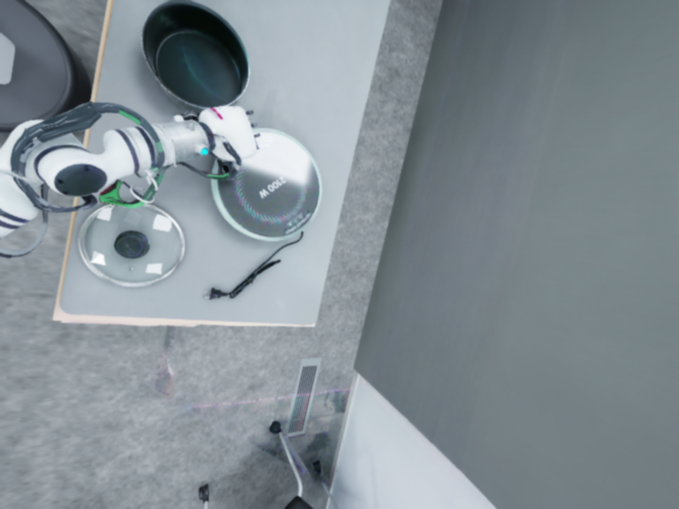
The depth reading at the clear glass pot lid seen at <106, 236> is 22 inches.
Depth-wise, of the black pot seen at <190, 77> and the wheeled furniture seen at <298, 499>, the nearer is the black pot.
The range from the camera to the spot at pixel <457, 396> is 47 inches.
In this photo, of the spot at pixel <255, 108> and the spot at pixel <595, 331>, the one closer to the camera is the spot at pixel <255, 108>.
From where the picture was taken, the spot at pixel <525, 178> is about 43 inches away.
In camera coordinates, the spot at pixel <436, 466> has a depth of 49 inches.
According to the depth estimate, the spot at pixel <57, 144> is 12 inches from the camera.
